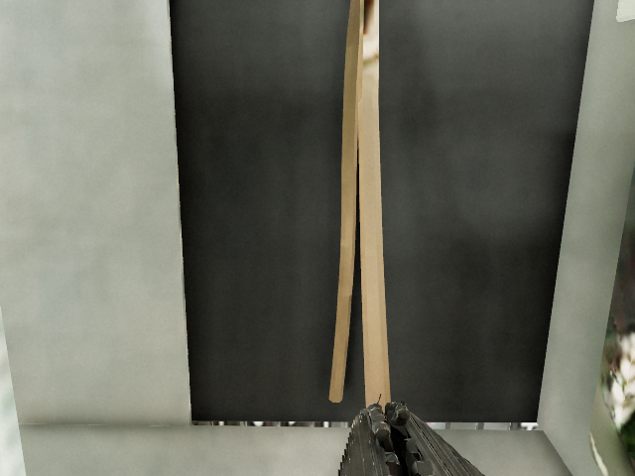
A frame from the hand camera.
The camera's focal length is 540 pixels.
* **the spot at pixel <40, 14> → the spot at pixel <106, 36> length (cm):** 2.0
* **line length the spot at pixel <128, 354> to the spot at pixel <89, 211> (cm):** 5.2
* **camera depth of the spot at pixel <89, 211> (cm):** 17.6
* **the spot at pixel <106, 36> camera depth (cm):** 16.2
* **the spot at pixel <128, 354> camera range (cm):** 19.0
